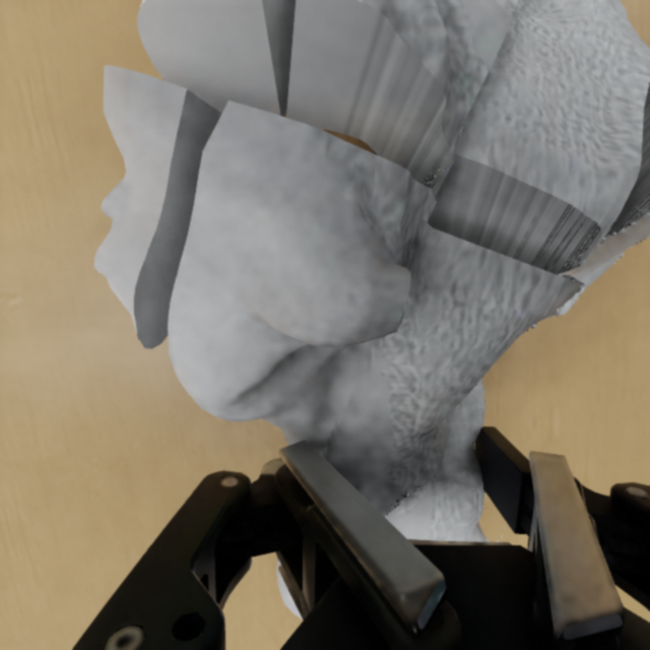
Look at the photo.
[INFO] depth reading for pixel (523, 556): 8.8 cm
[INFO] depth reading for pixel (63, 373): 20.8 cm
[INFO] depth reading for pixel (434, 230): 8.7 cm
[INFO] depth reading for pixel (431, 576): 6.9 cm
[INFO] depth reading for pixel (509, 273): 8.8 cm
